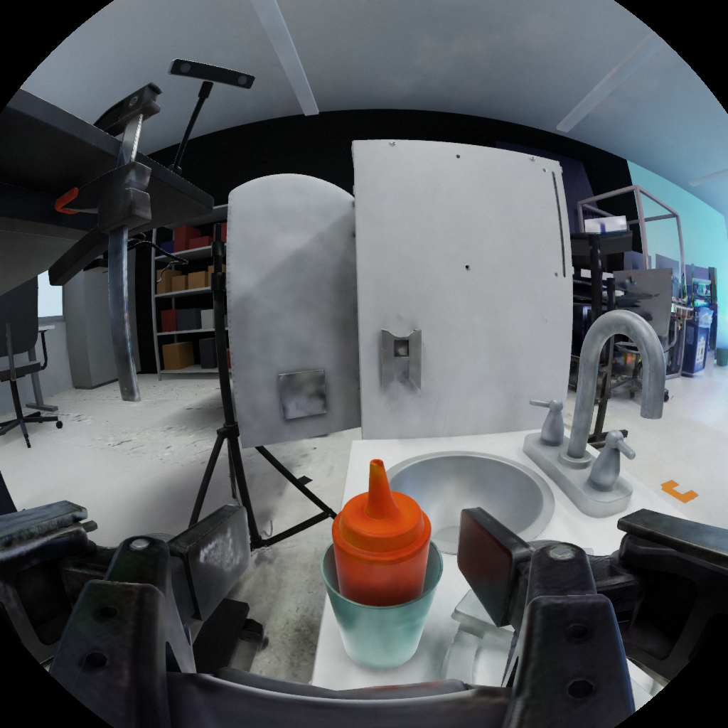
Along the viewing direction, how far away is the surface at (129, 175), in inches? Leave out the unit.
5.2
Check whether the distance from the camera to the teal cup at (376, 636) exceeds 2 in. (yes/no)
yes
What is the direct line distance between the grey faucet at (649, 411) and the faucet handle at (609, 475), in inches? Leave out the unit.
2.7
How much distance separates the camera from the grey faucet at (649, 411), in inches? Leave out the unit.
5.8
Compute the depth of the faucet handle at (609, 475) in camera coordinates. In inches, please. Leave out the unit.
7.2
From this vantage point, how far off is the surface at (439, 421), in inches? Leave out the unit.
14.6
